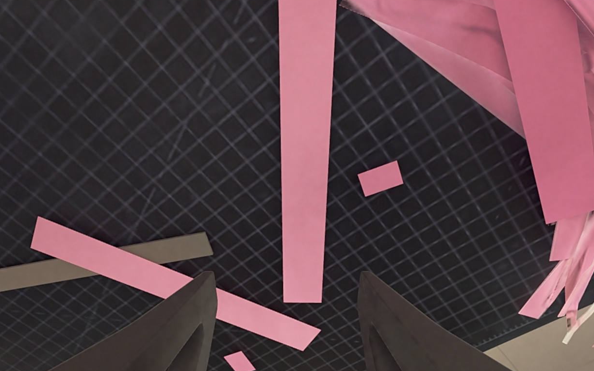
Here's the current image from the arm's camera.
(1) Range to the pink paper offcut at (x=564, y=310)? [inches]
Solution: approx. 6.2 in
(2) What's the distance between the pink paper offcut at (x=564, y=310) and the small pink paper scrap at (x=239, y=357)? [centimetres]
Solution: approx. 17.9 cm
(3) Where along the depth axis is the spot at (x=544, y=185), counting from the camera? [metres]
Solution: approx. 0.129 m
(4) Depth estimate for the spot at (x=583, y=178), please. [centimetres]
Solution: approx. 12.6 cm
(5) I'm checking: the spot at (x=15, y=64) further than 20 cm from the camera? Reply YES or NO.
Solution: NO
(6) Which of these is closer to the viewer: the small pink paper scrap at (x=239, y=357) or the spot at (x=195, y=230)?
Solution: the spot at (x=195, y=230)
